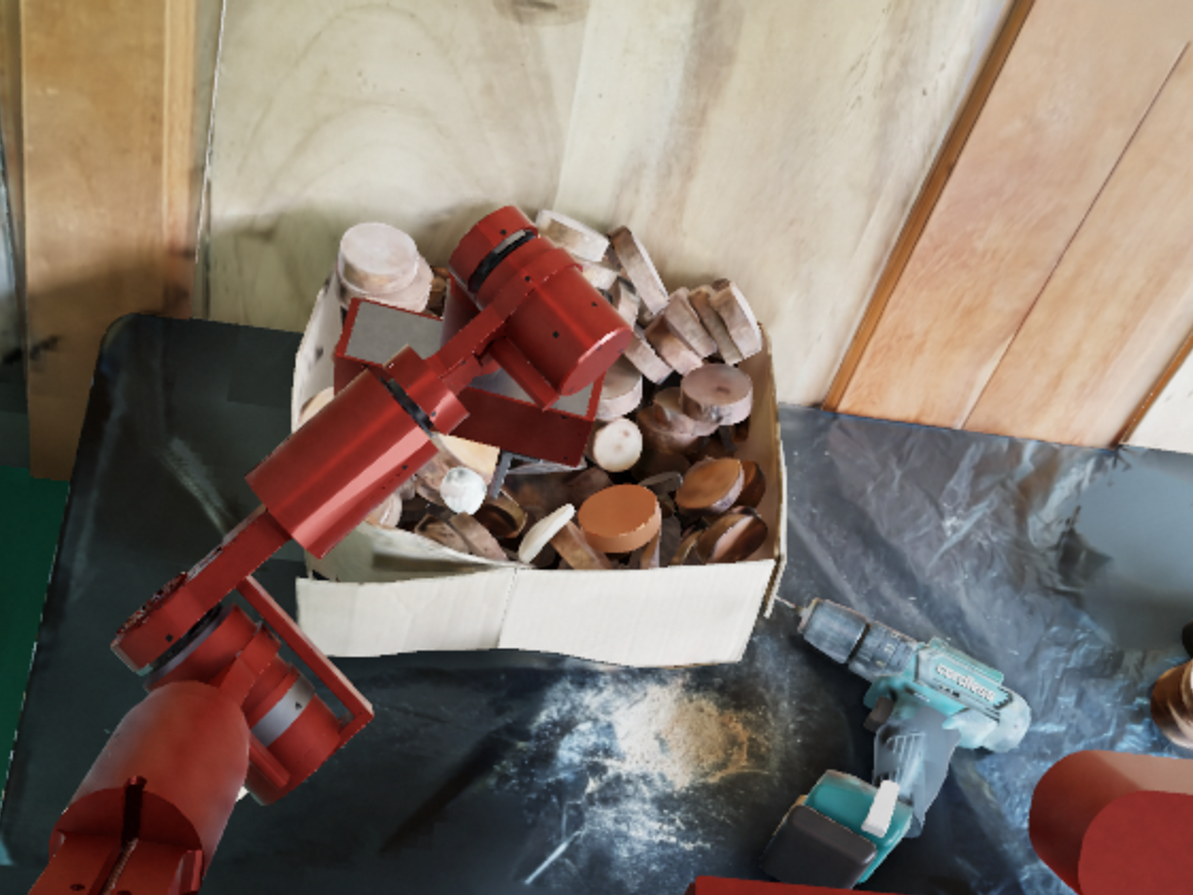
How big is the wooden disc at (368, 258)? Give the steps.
Actual size ~ 6.0 cm
Edges: (338, 258), (416, 258)
Size in the image = 416 - 338 = 78 px
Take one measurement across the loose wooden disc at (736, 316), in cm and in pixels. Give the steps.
Actual size ~ 5.5 cm
Edges: (721, 291), (758, 352)
Size in the image = sqrt((758 - 721)**2 + (352 - 291)**2) = 71 px
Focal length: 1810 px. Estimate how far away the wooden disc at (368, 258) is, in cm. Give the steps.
Distance = focal length * actual size / size in the image = 1810 * 6.0 / 78 = 139.2 cm
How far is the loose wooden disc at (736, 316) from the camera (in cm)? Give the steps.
Distance = focal length * actual size / size in the image = 1810 * 5.5 / 71 = 140.2 cm
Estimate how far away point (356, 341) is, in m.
1.100
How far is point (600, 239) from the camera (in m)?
1.396
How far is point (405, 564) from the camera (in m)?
1.331
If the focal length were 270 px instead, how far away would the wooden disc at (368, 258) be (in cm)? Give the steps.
Distance = focal length * actual size / size in the image = 270 * 6.0 / 78 = 20.8 cm
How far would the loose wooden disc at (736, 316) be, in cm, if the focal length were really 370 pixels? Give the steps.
Distance = focal length * actual size / size in the image = 370 * 5.5 / 71 = 28.7 cm
